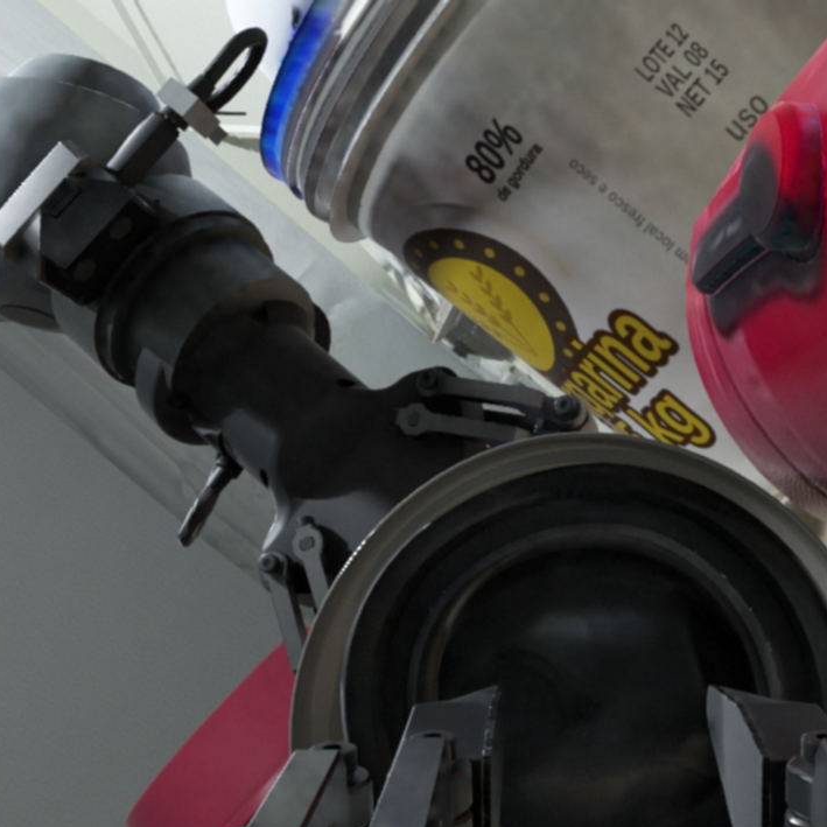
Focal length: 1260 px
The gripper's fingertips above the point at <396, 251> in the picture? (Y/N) N
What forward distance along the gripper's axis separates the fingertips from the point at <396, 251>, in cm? 37 cm
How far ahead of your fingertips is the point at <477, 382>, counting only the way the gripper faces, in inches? 7 in
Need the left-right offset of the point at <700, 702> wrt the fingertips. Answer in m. right: 0.02 m
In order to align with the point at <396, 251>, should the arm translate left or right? left
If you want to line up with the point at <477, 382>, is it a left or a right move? left
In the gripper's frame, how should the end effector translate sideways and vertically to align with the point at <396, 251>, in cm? left: 8 cm, up: 10 cm
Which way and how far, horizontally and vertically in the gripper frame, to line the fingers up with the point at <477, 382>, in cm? left: 3 cm, up: 5 cm
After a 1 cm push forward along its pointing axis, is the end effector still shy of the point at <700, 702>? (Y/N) Y
